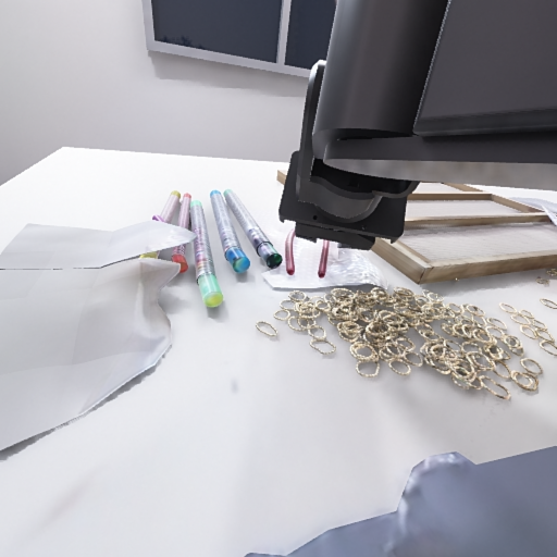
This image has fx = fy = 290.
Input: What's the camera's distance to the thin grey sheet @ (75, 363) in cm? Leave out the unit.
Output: 17.3
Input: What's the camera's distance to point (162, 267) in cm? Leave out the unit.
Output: 23.9
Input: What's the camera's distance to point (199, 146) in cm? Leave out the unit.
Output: 178.6
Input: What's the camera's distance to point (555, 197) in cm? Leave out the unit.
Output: 83.3
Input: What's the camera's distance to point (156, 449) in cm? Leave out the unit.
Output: 14.1
